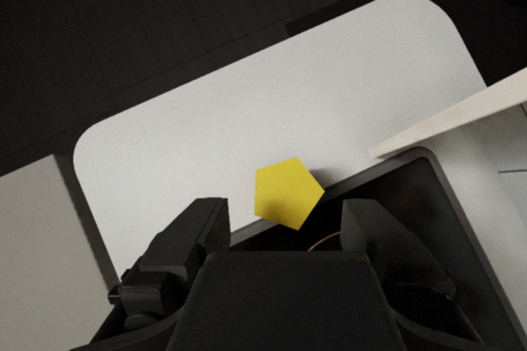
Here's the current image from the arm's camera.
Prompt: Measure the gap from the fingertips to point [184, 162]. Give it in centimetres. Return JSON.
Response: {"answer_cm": 10.2}

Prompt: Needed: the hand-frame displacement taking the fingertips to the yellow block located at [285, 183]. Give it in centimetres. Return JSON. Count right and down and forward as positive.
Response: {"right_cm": 0.0, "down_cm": -0.3, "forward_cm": 2.8}

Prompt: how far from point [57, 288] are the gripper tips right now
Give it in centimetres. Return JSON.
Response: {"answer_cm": 34.4}

